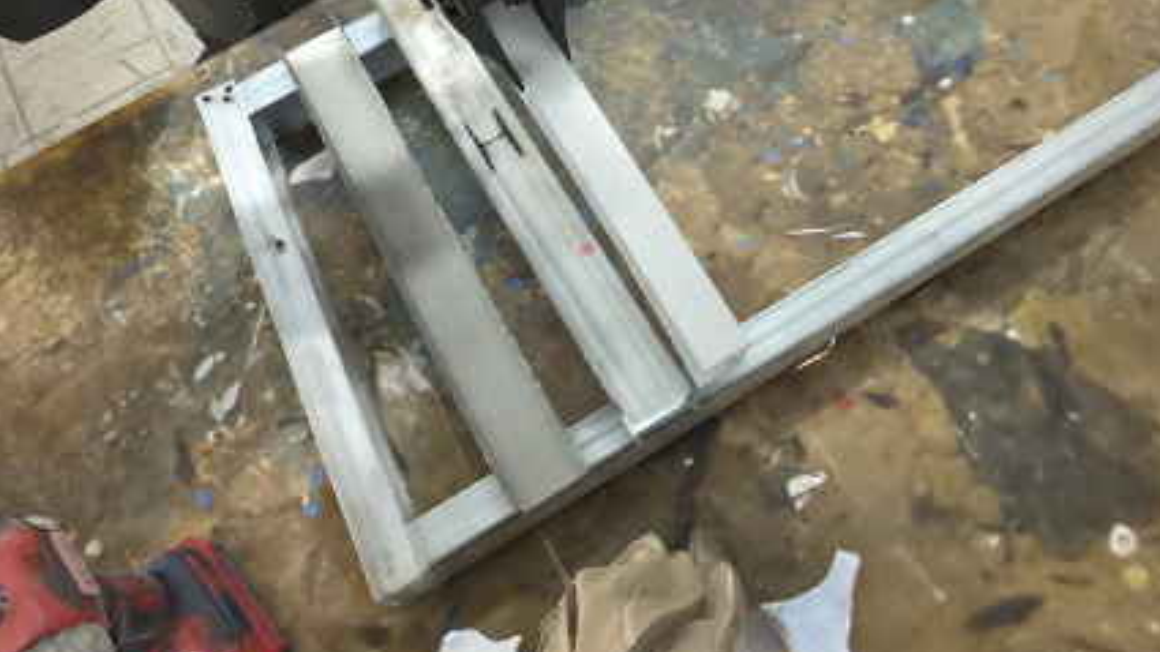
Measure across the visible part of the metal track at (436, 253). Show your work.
Actual size ≈ 5.8 cm
Endpoints: (393, 278), (460, 240)
Size in pixels = √((460 - 393)² + (278 - 240)²) = 77 px
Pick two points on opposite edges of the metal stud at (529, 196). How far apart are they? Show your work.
Actual size ≈ 5.0 cm
Endpoints: (499, 214), (557, 180)
Size in pixels = √((557 - 499)² + (214 - 180)²) = 67 px
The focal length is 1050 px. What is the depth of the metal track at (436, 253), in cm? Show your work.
Distance from the camera = focal length × actual size / size in pixels = 1050 × 5.8 / 77 = 79.1 cm
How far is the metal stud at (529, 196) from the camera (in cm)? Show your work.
Distance from the camera = focal length × actual size / size in pixels = 1050 × 5.0 / 67 = 78.4 cm
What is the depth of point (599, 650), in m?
0.638
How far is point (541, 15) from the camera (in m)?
0.741
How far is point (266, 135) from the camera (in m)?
0.928
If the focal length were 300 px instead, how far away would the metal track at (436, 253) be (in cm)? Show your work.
Distance from the camera = focal length × actual size / size in pixels = 300 × 5.8 / 77 = 22.6 cm
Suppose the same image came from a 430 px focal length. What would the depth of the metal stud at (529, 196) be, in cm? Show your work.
Distance from the camera = focal length × actual size / size in pixels = 430 × 5.0 / 67 = 32.1 cm
